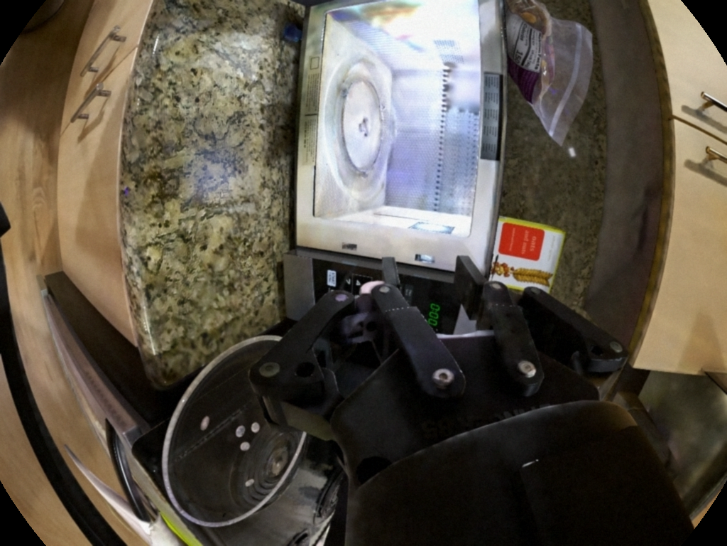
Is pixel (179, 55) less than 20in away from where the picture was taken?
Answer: Yep.
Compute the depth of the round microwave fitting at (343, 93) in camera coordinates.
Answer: About 14.5in.
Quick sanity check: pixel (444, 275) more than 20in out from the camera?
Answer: Nope.
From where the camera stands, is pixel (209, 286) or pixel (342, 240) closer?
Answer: Pixel (209, 286).
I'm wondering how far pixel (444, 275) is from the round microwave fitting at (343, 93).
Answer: About 11.7in.
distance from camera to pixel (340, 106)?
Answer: About 15.4in.
